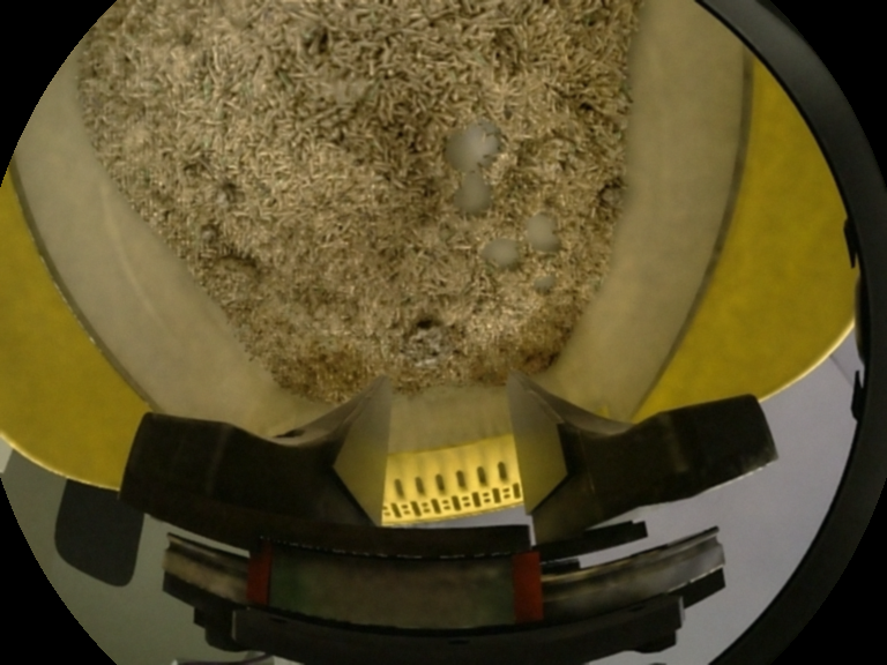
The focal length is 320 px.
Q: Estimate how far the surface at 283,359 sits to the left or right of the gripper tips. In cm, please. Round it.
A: Estimate: 11 cm left.
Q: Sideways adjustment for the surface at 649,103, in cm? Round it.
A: Estimate: 9 cm right.
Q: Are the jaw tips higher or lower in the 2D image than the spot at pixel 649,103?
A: In the 2D image, the jaw tips appear lower than the spot at pixel 649,103.
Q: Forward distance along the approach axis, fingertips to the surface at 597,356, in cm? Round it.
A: 3 cm forward.
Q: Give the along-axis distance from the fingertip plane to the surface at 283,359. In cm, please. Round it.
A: It's 4 cm.
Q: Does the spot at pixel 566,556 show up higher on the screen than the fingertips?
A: No.
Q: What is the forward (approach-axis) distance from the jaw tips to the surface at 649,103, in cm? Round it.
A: Something like 5 cm.
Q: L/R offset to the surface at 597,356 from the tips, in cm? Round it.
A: 10 cm right to line up with the surface at 597,356.
